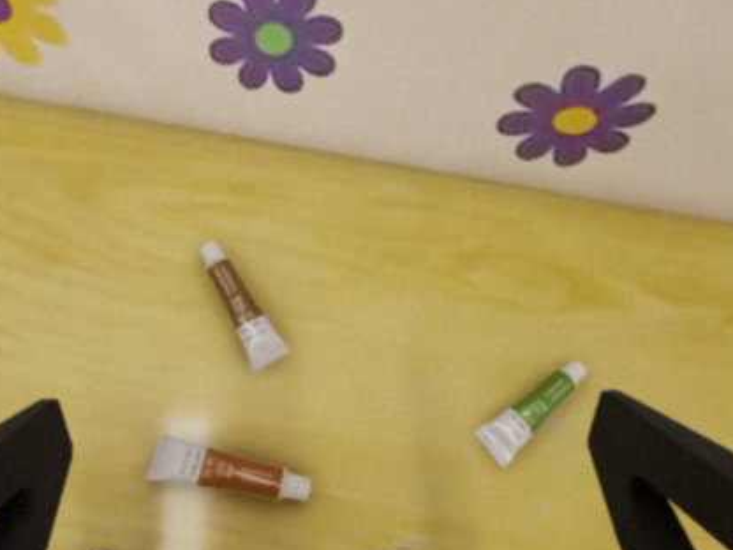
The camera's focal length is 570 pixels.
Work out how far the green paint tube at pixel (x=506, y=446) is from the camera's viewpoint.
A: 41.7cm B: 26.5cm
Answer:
B
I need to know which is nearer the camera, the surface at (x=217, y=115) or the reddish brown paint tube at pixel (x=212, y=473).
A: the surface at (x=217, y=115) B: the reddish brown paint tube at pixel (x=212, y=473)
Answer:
B
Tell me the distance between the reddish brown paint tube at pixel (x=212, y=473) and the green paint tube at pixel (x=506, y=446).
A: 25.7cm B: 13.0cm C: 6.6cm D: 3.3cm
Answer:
B
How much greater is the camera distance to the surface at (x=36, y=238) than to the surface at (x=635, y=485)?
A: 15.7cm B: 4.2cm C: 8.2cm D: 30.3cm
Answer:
A
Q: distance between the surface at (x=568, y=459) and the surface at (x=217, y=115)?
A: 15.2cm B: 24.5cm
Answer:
B
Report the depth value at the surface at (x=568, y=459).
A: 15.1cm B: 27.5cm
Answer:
B
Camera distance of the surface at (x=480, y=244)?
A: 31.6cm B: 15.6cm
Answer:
A
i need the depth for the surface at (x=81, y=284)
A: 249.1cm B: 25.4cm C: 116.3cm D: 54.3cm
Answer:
B
